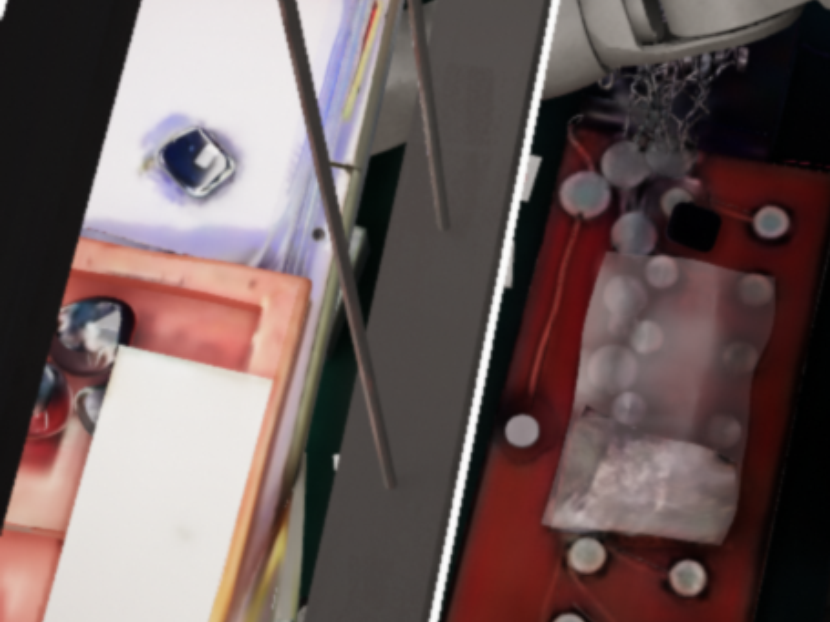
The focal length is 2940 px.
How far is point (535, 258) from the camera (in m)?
2.67
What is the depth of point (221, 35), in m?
2.06
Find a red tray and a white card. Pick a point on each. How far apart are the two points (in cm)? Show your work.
Red tray: pixel (219, 334), depth ~ 195.4 cm
White card: pixel (139, 564), depth ~ 186.8 cm
Gap across the image ~ 14.7 cm
Depth gap = 195.4 - 186.8 = 8.6 cm
Straight-line distance = sqrt(gap across the image**2 + depth gap**2) = sqrt(14.7**2 + 8.6**2) = 17.0 cm
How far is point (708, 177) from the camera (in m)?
2.68
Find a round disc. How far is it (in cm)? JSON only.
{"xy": [628, 168], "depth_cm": 267.2}
